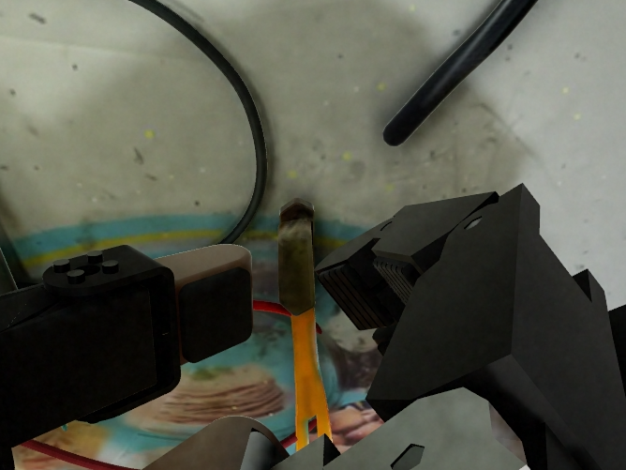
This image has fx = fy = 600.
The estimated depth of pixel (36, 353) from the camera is 0.128 meters.
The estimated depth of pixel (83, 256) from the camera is 0.150 meters.
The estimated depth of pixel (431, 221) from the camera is 0.126 meters.
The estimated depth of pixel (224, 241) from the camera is 0.202 meters.
